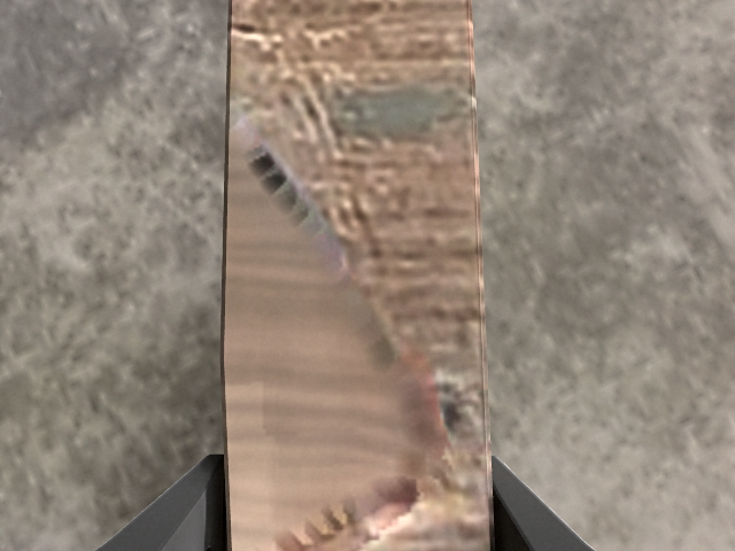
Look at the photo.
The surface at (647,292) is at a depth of twenty-three centimetres.
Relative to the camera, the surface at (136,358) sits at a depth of twenty-three centimetres.
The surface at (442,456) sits ten centimetres from the camera.
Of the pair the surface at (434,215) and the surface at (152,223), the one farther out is the surface at (152,223).
